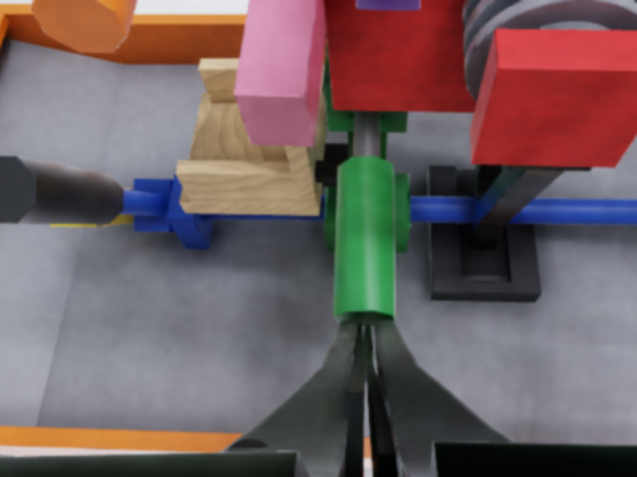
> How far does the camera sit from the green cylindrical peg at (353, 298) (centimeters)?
13.7
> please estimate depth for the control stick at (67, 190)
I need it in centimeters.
14.9
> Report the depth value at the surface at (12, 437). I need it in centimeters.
19.6
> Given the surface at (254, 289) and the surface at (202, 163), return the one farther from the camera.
surface at (254, 289)
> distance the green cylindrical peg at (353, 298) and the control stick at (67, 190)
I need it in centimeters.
7.4
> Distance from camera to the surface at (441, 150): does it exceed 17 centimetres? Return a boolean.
True
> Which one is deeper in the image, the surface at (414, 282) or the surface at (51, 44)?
surface at (51, 44)
